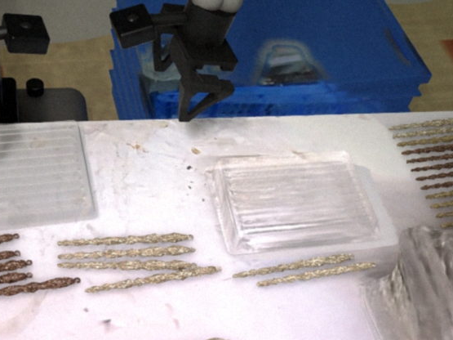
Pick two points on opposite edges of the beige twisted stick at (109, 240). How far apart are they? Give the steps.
True span ≈ 15.8 cm
Endpoints: (58, 242), (193, 237)
Apparent span = √((193 - 58)² + (242 - 237)²) = 135 px
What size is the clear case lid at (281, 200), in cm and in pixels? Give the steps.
True span ≈ 19.6 cm
Endpoints: (215, 208), (365, 192)
Apparent span = √((365 - 215)² + (208 - 192)²) = 151 px
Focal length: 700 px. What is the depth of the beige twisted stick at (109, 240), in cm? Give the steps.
Distance from the camera = focal length × true span / apparent span = 700 × 15.8 / 135 = 81.9 cm
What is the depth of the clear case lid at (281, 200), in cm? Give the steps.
Distance from the camera = focal length × true span / apparent span = 700 × 19.6 / 151 = 90.9 cm
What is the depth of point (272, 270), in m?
0.832
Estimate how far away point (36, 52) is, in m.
0.738
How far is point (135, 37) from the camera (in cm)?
76.1
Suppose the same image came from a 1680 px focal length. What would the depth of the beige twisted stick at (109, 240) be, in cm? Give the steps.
Distance from the camera = focal length × true span / apparent span = 1680 × 15.8 / 135 = 196.6 cm
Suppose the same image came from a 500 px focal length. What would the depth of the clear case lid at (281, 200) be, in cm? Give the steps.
Distance from the camera = focal length × true span / apparent span = 500 × 19.6 / 151 = 64.9 cm
